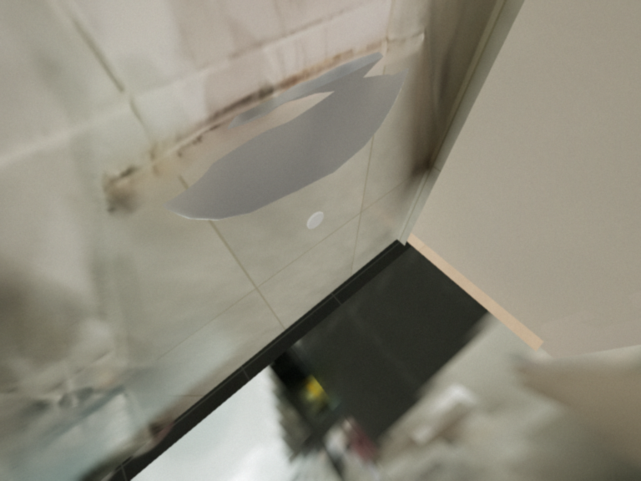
Q: I'd like the distance from the camera to the spot at pixel [345, 129].
A: About 39 cm.
Q: How far into the scene is the grey half-oval slab seen at [290, 170], counting from the camera?
A: About 37 cm.
Q: Which is further into the scene, the spot at pixel [347, 139] or the spot at pixel [302, 121]?
A: The spot at pixel [347, 139].
Q: how far is the spot at pixel [229, 208] from the grey half-oval slab seen at [290, 170] in real life
A: About 10 cm.
Q: The spot at pixel [330, 141] is how far from the camera?
A: About 38 cm.
Q: Work out how far the spot at pixel [229, 208] is from the camera's viewpoint.
A: About 34 cm.
